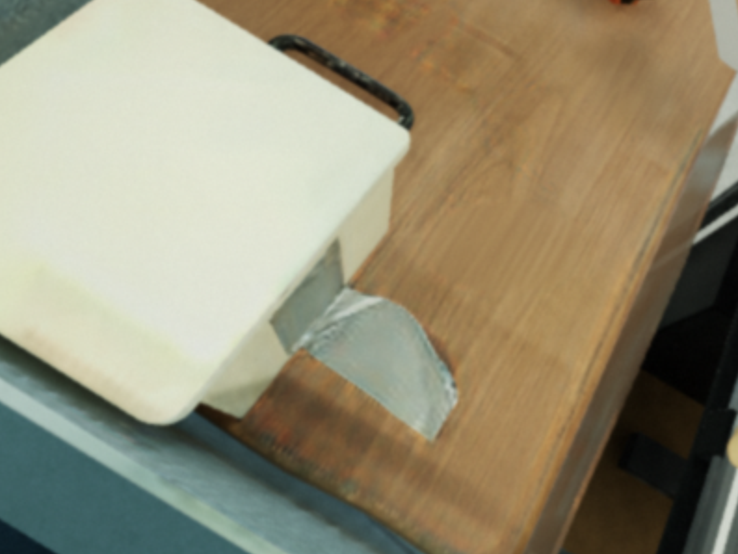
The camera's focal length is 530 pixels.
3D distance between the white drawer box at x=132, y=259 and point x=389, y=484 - 0.172 metres
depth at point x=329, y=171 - 0.242 metres
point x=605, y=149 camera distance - 0.360 metres
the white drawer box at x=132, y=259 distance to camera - 0.233 metres
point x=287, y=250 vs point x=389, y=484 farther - point x=389, y=484
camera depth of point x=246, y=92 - 0.256 metres
